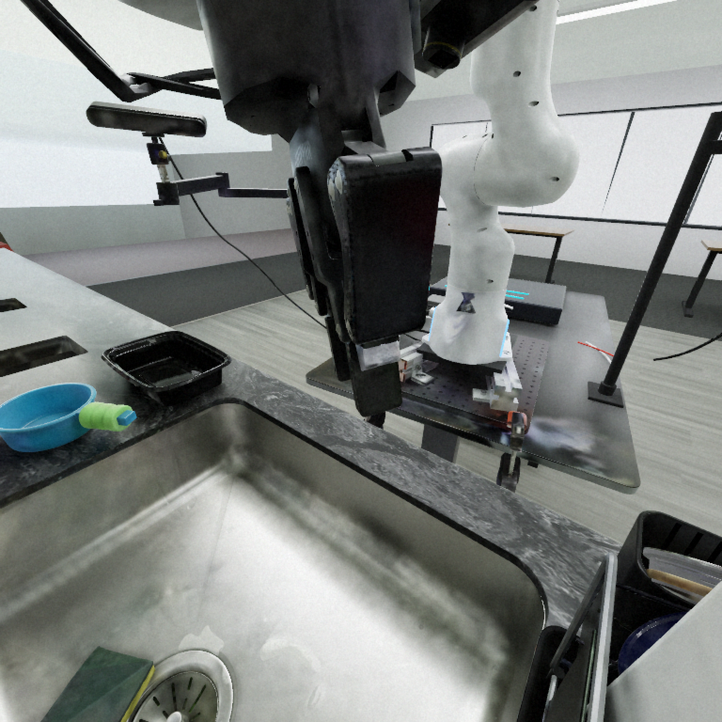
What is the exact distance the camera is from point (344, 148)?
0.355 ft

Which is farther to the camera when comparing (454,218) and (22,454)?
(454,218)

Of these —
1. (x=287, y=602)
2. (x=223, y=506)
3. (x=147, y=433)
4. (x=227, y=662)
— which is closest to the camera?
(x=227, y=662)

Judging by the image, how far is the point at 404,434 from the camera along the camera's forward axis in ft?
6.23

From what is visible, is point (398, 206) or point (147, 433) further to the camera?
point (147, 433)

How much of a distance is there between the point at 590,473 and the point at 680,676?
1.538ft

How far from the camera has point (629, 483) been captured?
19.80 inches

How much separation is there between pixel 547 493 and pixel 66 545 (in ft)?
5.50

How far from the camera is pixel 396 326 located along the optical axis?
124 millimetres

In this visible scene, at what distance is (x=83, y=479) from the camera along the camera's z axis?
474mm

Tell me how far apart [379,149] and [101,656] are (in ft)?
1.81

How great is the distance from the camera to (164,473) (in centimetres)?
56.4

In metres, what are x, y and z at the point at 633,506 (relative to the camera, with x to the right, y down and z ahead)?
(1.172, 0.625, 1.509)

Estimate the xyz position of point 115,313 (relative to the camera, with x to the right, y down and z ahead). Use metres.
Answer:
(-0.673, -0.130, 0.959)

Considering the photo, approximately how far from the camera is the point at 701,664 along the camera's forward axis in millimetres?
111

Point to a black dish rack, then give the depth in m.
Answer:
[569,682], 0.169 m

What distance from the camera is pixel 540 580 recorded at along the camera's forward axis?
337 millimetres

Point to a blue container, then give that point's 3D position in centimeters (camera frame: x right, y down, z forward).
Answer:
(58, 408), at (-47.4, 7.4, 54.9)

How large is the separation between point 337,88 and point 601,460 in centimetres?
62.8
